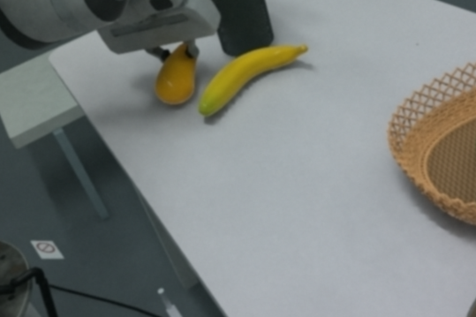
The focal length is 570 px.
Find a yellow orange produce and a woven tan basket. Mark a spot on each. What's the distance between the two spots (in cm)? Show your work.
Yellow orange produce: pixel (179, 69), depth ≈ 89.1 cm
Woven tan basket: pixel (460, 182), depth ≈ 63.0 cm
Gap in the image plane ≈ 37.1 cm
Depth gap = 89.1 - 63.0 = 26.1 cm
Total distance = √(gap in the image plane² + depth gap²) = √(37.1² + 26.1²) = 45.4 cm
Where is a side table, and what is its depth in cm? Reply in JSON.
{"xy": [41, 105], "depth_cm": 171.5}
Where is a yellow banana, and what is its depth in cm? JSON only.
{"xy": [215, 101], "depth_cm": 82.6}
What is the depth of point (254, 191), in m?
0.70
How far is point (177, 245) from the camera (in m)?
0.67
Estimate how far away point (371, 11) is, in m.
1.00
